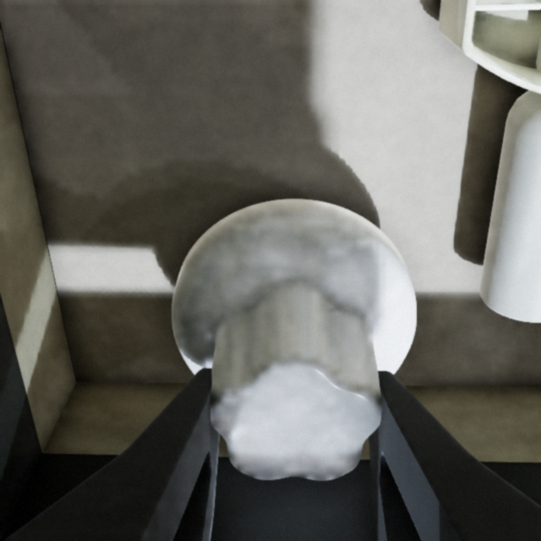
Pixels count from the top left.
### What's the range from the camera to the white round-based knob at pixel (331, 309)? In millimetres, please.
114 millimeters

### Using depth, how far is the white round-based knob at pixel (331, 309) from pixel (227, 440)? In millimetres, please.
29 millimeters

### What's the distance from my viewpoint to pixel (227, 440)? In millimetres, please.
107 millimeters

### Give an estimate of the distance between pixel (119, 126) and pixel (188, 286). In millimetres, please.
39 millimeters

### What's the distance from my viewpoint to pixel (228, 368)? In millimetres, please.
104 millimeters

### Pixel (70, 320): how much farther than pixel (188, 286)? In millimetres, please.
36 millimeters

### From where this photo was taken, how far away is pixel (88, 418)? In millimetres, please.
155 millimeters

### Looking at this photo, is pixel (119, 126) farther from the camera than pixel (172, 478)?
Yes

